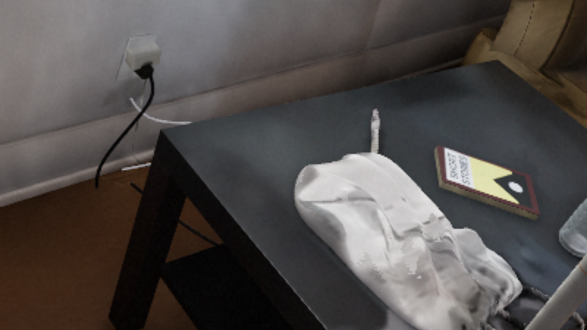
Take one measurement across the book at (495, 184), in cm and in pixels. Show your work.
True size ≈ 18.0 cm
Endpoints: (435, 164), (535, 198)
Size in the image = √((535 - 435)² + (198 - 164)²) = 106 px
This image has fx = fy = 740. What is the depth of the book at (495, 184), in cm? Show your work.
Depth = focal length × true size / size in the image = 740 × 18.0 / 106 = 125.7 cm
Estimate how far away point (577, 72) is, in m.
1.785
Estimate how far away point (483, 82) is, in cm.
156.8
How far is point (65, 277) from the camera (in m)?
1.413
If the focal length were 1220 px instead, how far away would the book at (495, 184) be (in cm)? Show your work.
Depth = focal length × true size / size in the image = 1220 × 18.0 / 106 = 207.2 cm
